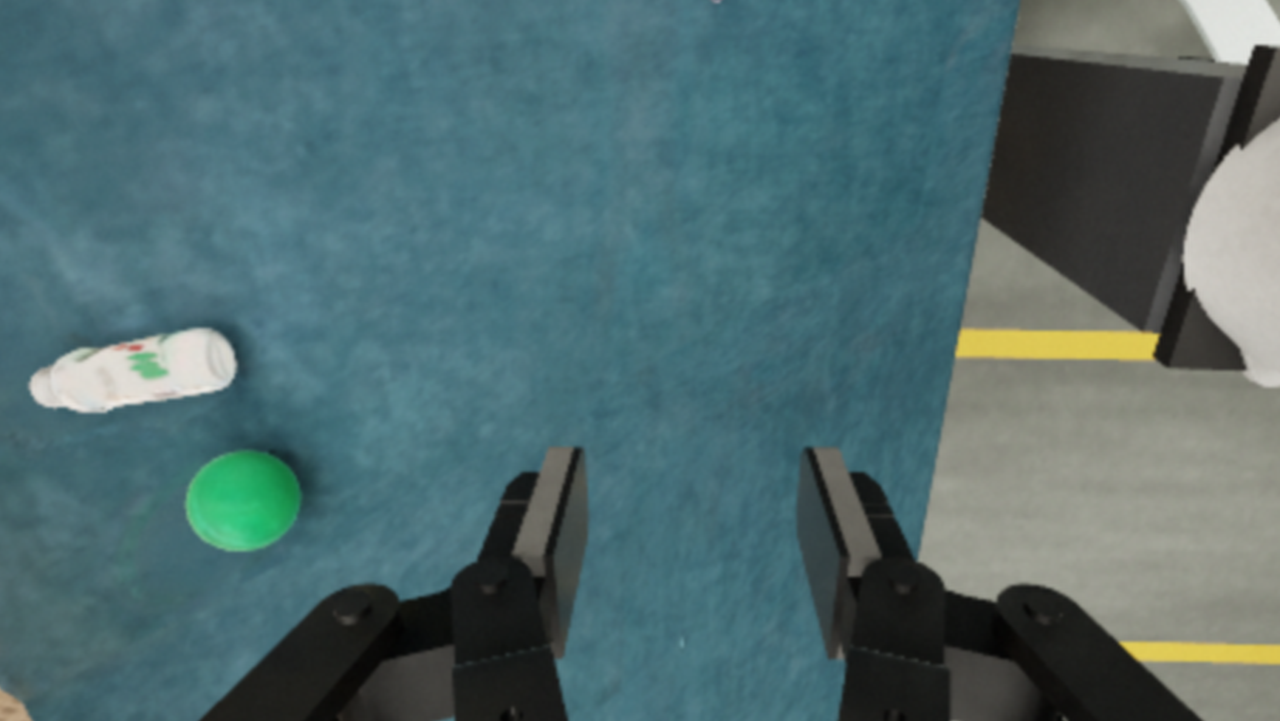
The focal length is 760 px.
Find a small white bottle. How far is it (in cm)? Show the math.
Location: (179, 374)
Opposite edges: (136, 339), (147, 401)
Size in the image = √((147 − 136)² + (401 − 339)²) = 63 px
Physical size ≈ 3.6 cm
Distance from the camera = focal length × physical size ÷ size in the image = 760 × 3.6 ÷ 63 = 43.4 cm
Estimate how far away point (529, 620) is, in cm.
10.6
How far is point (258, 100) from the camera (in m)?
0.403
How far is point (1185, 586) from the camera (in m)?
1.455
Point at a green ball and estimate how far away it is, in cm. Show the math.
Location: (264, 510)
Opposite edges: (243, 450), (243, 551)
Size in the image = 551 − 450 = 101 px
Physical size ≈ 6.1 cm
Distance from the camera = focal length × physical size ÷ size in the image = 760 × 6.1 ÷ 101 = 45.9 cm
